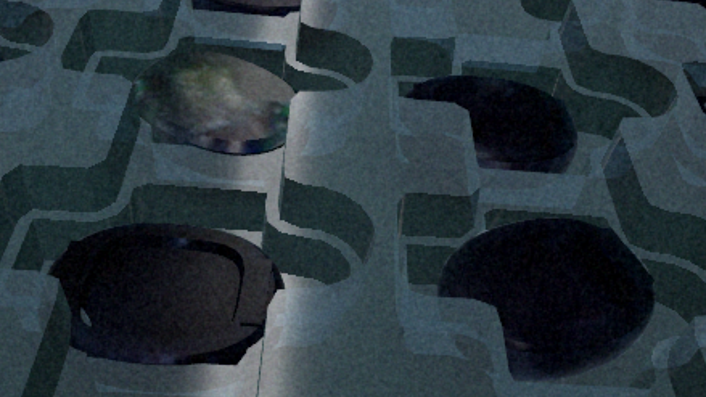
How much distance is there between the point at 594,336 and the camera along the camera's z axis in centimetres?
10.7

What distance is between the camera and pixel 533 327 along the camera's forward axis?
110 mm

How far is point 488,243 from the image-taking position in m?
0.12

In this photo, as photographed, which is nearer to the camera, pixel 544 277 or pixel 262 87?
pixel 544 277

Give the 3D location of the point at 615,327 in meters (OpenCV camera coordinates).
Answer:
(0.035, 0.017, 0.109)

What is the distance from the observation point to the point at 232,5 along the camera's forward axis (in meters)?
0.16

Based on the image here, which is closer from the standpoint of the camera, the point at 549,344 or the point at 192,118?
the point at 549,344

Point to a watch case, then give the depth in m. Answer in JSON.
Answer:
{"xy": [574, 301], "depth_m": 0.114}

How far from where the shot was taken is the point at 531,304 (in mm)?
113

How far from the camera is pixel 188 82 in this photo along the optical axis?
13.8 cm

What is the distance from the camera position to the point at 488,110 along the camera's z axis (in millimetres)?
145

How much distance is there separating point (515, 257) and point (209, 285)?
0.145 ft

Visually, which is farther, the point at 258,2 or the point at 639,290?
the point at 258,2

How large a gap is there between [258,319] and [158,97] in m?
0.05

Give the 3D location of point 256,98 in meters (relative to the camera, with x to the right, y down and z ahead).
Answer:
(-0.016, -0.017, 0.137)

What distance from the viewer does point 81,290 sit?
105 mm

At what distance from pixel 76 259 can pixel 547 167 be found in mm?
75
